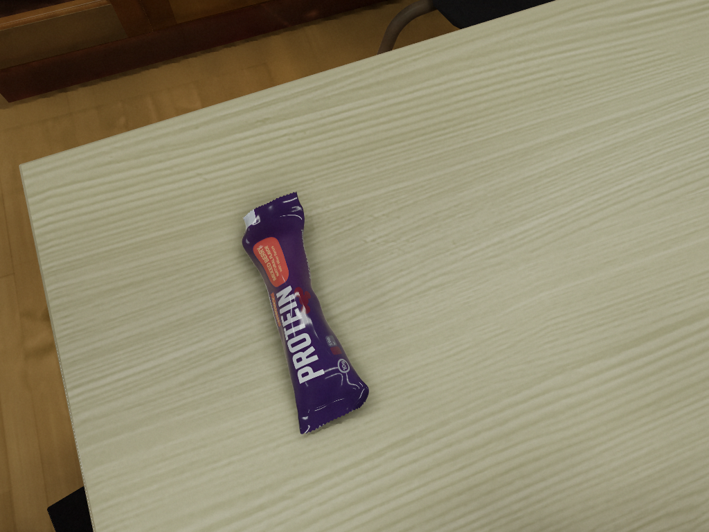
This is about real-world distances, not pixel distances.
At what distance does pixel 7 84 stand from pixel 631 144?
130.4cm

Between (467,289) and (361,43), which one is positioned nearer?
(467,289)

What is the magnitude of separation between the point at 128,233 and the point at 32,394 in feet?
2.726

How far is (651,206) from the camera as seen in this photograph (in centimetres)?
38.4

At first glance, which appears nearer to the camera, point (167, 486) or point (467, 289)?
point (167, 486)

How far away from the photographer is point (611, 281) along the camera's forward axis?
1.190 feet

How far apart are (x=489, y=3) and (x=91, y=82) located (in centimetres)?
93.4

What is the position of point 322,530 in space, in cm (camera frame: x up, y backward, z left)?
(-15.0, -30.4, 1.8)

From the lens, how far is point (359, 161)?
1.288ft

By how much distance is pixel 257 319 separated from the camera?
0.348 meters

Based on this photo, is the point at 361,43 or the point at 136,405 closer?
the point at 136,405

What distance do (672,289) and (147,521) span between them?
35.9cm

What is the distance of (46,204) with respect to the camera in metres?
0.374

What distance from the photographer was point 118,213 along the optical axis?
37.3cm

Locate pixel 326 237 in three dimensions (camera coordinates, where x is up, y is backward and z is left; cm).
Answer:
(2.0, -37.0, 1.9)

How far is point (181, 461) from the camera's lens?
31.6 centimetres

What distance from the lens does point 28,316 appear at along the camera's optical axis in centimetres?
106.7
